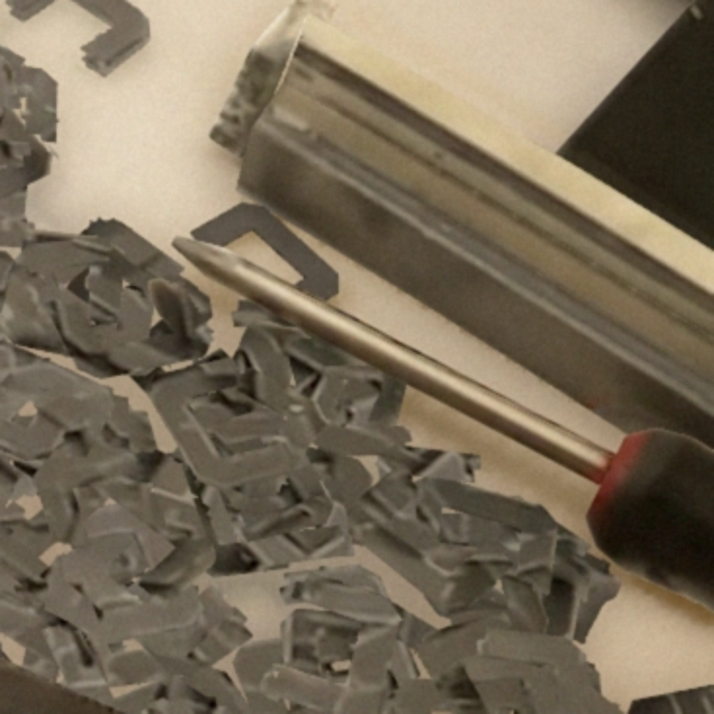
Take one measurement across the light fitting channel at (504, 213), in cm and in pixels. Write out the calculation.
True span ≈ 3.6 cm
Edge pixels: (438, 313), (547, 150)
Span in pixels = √((547 - 438)² + (313 - 150)²) = 196 px
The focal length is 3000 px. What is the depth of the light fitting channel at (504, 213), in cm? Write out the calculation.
Distance = focal length × true span / span in pixels = 3000 × 3.6 / 196 = 55.1 cm
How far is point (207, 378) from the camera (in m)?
0.511
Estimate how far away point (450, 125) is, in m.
0.531
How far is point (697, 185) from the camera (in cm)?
55.4
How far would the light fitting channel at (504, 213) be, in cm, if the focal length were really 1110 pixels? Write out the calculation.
Distance = focal length × true span / span in pixels = 1110 × 3.6 / 196 = 20.4 cm
